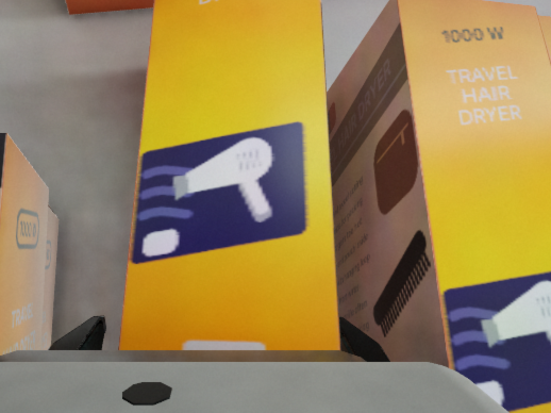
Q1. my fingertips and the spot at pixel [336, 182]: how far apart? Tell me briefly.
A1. I'd put it at 96 millimetres.

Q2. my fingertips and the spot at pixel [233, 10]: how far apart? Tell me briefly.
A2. I'd put it at 97 millimetres.

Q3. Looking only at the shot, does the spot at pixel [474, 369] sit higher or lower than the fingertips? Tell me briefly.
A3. In the shot, the spot at pixel [474, 369] appears lower than the fingertips.

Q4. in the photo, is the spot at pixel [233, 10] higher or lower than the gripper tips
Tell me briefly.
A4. The spot at pixel [233, 10] is higher in the photo.

